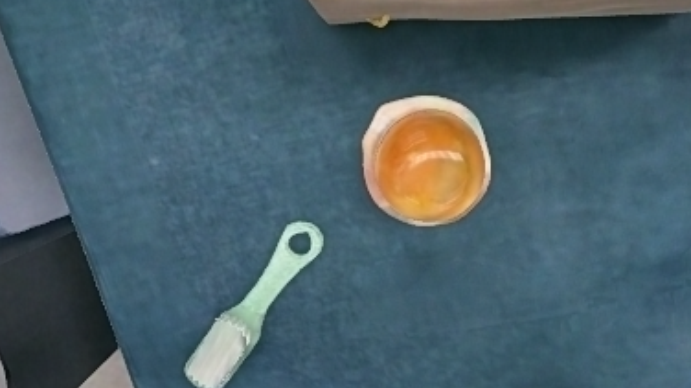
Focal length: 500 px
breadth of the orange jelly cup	8.8 cm.
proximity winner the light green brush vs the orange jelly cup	The orange jelly cup.
